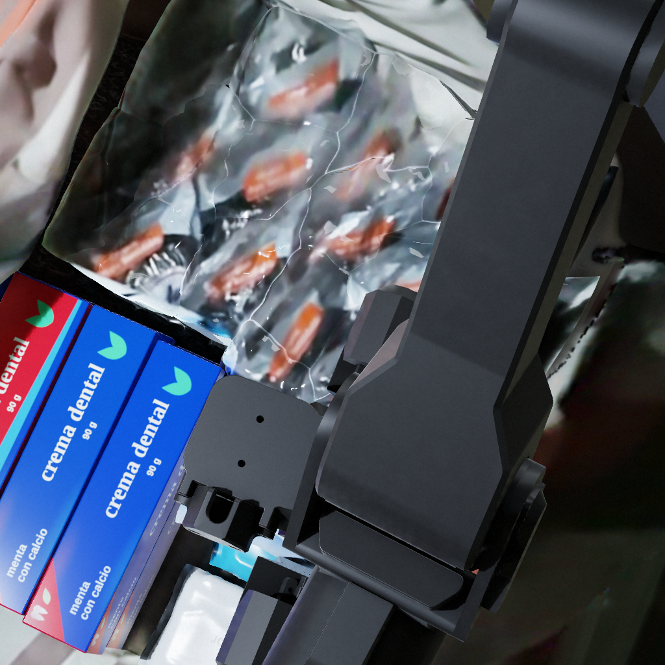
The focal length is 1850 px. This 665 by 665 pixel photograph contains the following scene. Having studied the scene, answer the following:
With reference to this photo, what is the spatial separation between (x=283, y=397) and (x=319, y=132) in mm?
205

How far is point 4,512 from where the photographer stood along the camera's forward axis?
2.923 feet

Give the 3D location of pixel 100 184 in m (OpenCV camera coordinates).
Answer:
(-0.115, -0.074, 0.919)

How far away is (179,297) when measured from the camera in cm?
91.7

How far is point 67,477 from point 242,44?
237 mm

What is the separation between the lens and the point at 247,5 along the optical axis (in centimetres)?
94.6

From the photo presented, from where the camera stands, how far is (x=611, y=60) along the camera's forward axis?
0.52 m

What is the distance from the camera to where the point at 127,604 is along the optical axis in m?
0.91

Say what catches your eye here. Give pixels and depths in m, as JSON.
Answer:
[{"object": "clear plastic packet", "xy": [195, 181], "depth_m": 0.921}]

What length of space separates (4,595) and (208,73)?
0.28 m

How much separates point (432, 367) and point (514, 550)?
0.08 meters

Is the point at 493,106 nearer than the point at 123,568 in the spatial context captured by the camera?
Yes

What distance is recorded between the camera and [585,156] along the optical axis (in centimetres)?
53.9

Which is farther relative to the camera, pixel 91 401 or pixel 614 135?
pixel 91 401

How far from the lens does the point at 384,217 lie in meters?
0.92

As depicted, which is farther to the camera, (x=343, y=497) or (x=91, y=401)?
(x=91, y=401)

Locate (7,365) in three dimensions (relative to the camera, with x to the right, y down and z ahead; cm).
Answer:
(-15.9, 1.6, 90.5)

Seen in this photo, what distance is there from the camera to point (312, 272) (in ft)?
2.96
